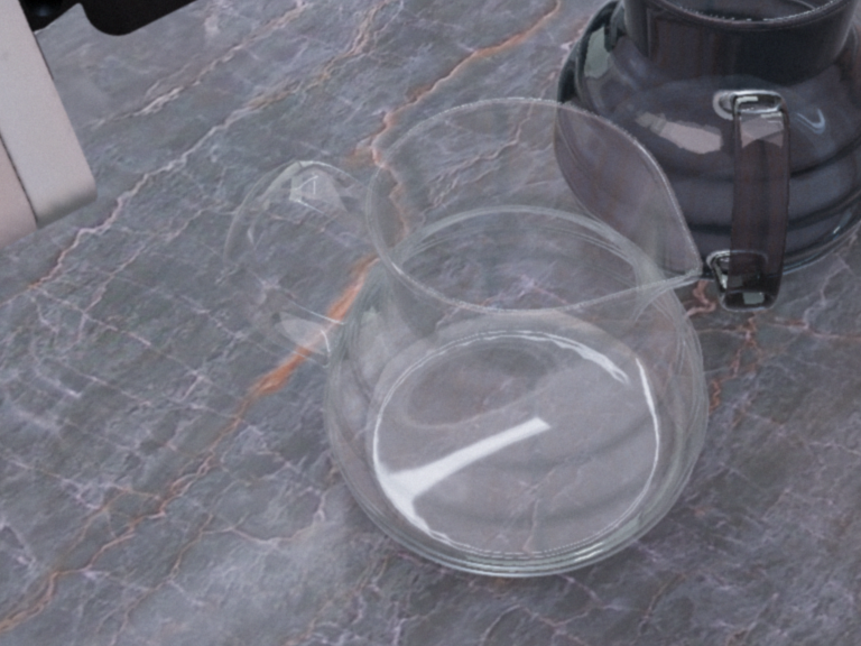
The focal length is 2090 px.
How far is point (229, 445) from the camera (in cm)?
59.2
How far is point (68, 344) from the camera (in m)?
0.617
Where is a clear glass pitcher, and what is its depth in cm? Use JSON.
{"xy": [494, 379], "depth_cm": 52.2}
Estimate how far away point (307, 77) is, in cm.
69.4
